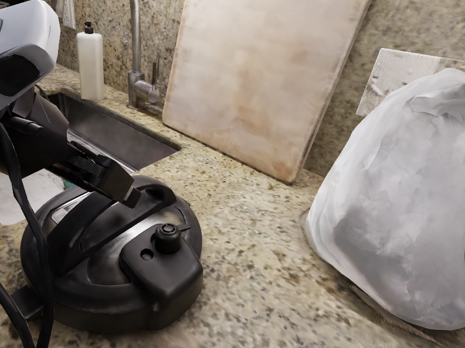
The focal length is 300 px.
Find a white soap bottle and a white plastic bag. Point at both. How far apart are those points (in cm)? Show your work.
White soap bottle: pixel (88, 63), depth ≈ 82.8 cm
White plastic bag: pixel (399, 192), depth ≈ 33.1 cm
Offset in the image plane ≈ 60.3 cm
Depth offset = 82.8 - 33.1 = 49.7 cm
Total distance = √(offset in the image plane² + depth offset²) = √(60.3² + 49.7²) = 78.1 cm
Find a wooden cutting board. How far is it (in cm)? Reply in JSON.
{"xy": [236, 67], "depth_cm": 62.3}
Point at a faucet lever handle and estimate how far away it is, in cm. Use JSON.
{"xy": [146, 89], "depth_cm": 78.4}
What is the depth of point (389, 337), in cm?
34.5
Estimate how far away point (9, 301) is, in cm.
14.9
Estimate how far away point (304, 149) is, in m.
0.563
